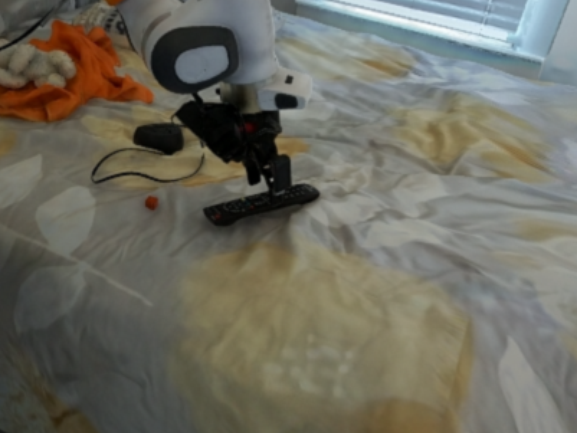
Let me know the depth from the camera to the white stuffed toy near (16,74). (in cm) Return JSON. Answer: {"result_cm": 116.6}
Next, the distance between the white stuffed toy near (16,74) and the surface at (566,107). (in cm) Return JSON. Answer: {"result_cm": 138.5}
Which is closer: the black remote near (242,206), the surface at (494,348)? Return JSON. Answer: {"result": "surface at (494,348)"}
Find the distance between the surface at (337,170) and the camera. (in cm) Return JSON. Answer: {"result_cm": 109.4}
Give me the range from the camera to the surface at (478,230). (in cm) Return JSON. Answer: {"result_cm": 95.8}
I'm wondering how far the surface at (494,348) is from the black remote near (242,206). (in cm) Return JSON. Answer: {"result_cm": 42.8}
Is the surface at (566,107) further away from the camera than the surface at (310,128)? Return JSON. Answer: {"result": true}
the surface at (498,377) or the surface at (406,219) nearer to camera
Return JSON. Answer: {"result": "surface at (498,377)"}
